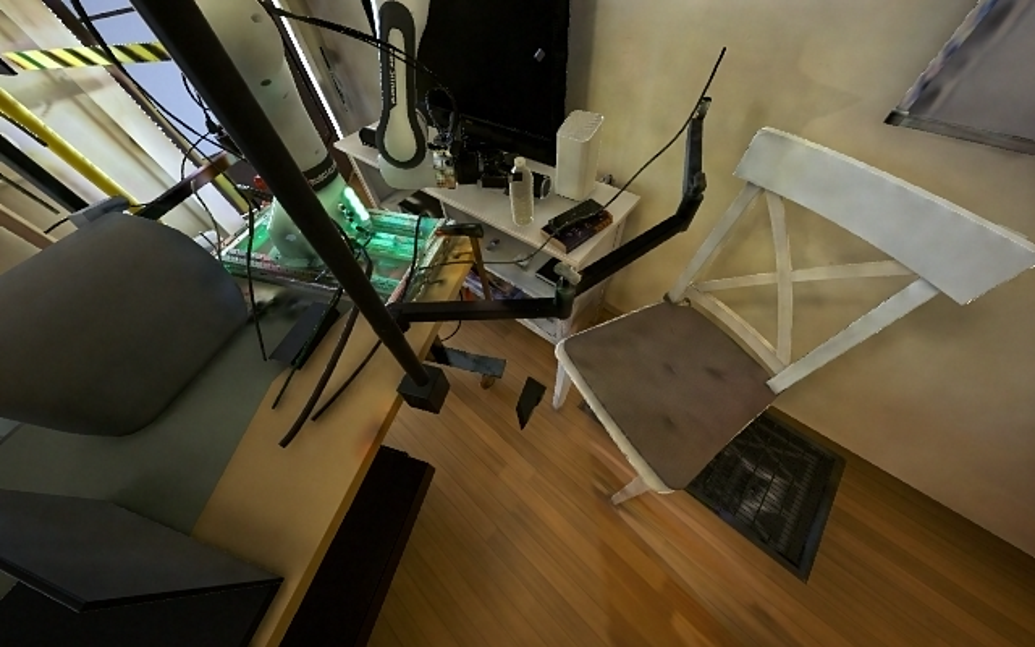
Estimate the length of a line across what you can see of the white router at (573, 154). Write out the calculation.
Actual size ≈ 12.4 cm
Endpoints: (556, 152), (598, 158)
Size in the image = √((598 − 556)² + (158 − 152)²) = 42 px
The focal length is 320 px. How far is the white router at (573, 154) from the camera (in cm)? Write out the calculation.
Depth = focal length × actual size ÷ size in the image = 320 × 12.4 ÷ 42 = 94.5 cm
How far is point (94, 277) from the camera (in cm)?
43.8
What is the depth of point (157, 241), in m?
0.49
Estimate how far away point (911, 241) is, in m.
0.52
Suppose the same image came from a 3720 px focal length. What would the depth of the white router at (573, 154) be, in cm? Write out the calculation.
Depth = focal length × actual size ÷ size in the image = 3720 × 12.4 ÷ 42 = 1098.3 cm
